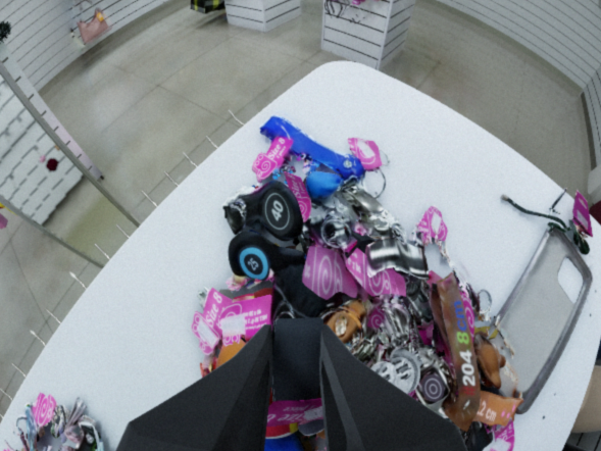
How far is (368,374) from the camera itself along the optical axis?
66 millimetres

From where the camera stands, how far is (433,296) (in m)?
0.163

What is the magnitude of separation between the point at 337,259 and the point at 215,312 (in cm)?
9.1

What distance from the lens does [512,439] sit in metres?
0.150

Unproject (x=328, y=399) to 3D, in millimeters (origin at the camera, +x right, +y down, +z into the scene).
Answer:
(10, 62, 90)

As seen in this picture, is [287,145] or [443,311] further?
[287,145]

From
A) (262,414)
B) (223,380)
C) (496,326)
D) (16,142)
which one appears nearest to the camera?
(223,380)

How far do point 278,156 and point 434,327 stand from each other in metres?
0.188

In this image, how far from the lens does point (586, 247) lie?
0.207 m

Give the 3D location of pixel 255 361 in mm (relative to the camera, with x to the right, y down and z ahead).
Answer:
(-13, 39, 75)

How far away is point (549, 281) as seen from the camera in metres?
0.208

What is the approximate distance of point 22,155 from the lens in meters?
0.579

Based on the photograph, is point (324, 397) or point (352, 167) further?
point (352, 167)

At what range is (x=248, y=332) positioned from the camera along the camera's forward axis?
16.8cm

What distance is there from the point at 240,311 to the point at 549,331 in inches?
10.83

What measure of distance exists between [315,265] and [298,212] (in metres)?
0.049

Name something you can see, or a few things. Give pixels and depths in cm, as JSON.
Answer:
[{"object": "royal blue key fob", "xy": [310, 147], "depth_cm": 26.0}]

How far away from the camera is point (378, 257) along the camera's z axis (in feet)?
0.614
